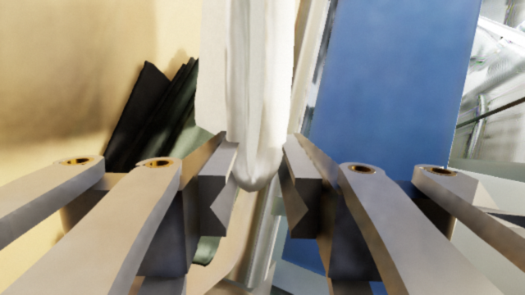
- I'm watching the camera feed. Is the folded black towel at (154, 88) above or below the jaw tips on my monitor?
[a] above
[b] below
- [a] above
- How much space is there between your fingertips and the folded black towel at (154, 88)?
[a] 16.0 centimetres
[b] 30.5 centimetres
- [a] 16.0 centimetres
